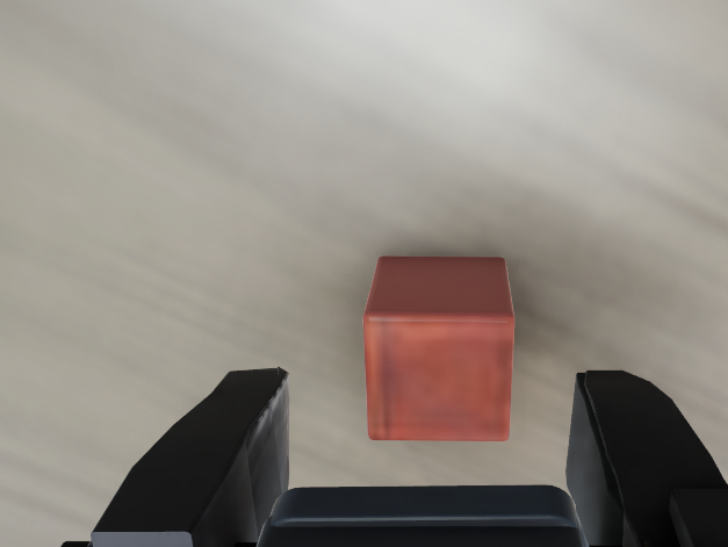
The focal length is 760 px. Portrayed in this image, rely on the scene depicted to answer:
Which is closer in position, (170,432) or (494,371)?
(170,432)

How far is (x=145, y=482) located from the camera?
0.101 metres

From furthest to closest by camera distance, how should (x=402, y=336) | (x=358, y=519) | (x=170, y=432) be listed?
(x=402, y=336), (x=170, y=432), (x=358, y=519)

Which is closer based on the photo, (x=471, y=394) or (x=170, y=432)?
(x=170, y=432)

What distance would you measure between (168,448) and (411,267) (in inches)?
2.85

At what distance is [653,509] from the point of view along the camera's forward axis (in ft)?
0.320

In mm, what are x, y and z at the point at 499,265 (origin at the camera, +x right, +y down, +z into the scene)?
(30, -1, 165)

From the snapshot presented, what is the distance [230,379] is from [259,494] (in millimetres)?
22

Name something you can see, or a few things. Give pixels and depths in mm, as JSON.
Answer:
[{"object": "red cube", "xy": [458, 384], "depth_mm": 149}]

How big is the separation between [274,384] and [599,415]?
0.053 meters

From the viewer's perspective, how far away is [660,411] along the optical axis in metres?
0.115

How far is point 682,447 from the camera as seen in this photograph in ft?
0.352

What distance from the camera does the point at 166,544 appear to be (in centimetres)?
9.2

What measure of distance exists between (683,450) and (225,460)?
0.065 m

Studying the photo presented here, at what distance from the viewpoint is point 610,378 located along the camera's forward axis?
0.128 meters

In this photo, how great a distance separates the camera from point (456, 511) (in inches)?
2.56

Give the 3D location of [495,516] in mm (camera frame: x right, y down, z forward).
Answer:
(11, 21, 64)

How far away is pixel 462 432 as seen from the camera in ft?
0.501
